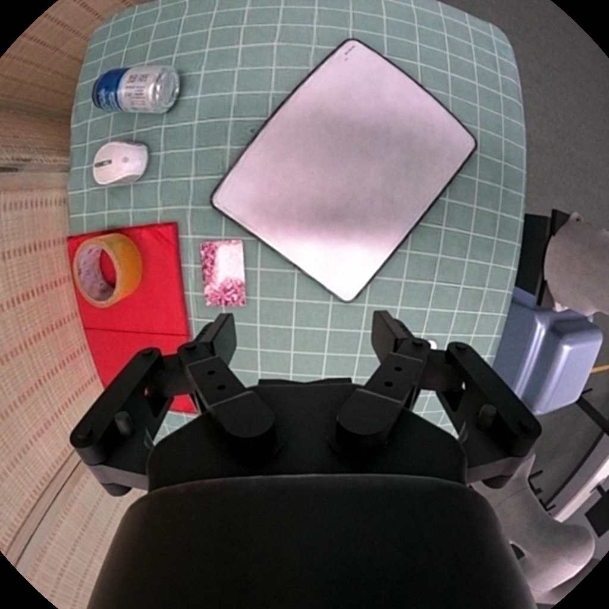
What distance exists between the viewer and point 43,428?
9.97 inches

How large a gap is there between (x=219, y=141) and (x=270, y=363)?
0.309 meters

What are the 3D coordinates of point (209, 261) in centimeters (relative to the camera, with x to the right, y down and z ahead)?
(-12.2, -5.5, 33.0)

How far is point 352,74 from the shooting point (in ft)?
0.805

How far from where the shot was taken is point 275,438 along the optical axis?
58mm

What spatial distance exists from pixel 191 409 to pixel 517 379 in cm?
69.2

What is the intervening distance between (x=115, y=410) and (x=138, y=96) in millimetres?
335

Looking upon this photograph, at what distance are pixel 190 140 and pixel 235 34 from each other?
172 millimetres

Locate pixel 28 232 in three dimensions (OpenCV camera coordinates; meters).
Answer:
(-0.407, -0.106, 0.237)

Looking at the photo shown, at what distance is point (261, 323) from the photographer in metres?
0.362

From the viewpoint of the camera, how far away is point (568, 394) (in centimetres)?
39.8

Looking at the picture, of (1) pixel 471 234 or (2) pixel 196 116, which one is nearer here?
(2) pixel 196 116

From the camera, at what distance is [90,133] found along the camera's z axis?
0.260m

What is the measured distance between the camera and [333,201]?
0.304 m

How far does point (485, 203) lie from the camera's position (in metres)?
0.302

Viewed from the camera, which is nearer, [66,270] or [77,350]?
[66,270]

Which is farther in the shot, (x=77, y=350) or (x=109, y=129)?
(x=77, y=350)
